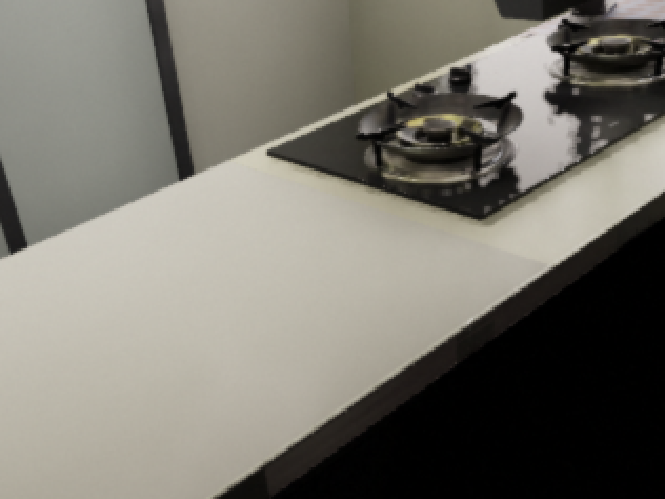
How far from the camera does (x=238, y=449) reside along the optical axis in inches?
28.51

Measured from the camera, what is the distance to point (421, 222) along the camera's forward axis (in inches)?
43.17

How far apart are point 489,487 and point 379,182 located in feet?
1.454

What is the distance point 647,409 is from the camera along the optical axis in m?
1.344

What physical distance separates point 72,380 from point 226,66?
2.370 metres

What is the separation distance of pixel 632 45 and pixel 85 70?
173.4 centimetres

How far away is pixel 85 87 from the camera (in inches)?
104.61

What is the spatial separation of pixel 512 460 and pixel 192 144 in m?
2.225

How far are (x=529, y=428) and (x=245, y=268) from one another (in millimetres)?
418

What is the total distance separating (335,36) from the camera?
11.222ft

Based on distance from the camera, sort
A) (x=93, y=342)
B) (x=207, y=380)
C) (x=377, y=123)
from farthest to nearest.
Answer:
(x=377, y=123)
(x=93, y=342)
(x=207, y=380)

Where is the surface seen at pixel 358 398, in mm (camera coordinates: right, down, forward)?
(25, 143, 778)

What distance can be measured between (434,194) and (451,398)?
0.330 metres

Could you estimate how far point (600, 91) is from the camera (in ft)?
4.694

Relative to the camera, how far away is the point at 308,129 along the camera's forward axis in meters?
1.450

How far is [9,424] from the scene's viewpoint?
2.553 feet

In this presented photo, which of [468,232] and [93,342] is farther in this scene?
[468,232]

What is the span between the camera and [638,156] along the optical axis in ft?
3.996

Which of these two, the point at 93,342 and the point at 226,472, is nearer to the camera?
the point at 226,472

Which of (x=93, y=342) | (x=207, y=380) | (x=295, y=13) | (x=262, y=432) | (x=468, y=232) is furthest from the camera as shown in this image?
(x=295, y=13)

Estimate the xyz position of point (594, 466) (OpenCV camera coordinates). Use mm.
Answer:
(395, 330, 1265)

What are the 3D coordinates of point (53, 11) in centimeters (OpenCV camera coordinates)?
(-85.9, -73.1, 251.5)

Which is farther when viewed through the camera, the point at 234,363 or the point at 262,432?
the point at 234,363
